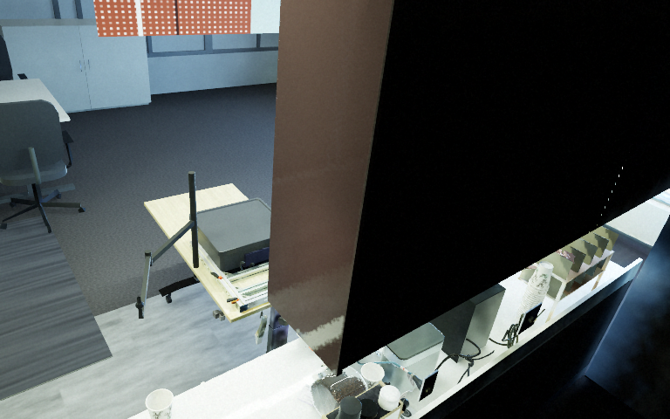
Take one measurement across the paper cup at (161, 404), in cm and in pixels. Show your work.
Physical size ~ 9.5 cm
Edges: (145, 404), (172, 404)
Size in the image = 172 - 145 = 27 px
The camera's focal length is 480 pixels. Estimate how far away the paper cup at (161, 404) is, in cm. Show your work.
Depth = focal length * physical size / size in the image = 480 * 9.5 / 27 = 168.9 cm
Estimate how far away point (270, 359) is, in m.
1.957
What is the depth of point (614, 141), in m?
1.624
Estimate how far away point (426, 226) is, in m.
1.114
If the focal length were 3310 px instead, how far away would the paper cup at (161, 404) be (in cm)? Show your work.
Depth = focal length * physical size / size in the image = 3310 * 9.5 / 27 = 1164.6 cm
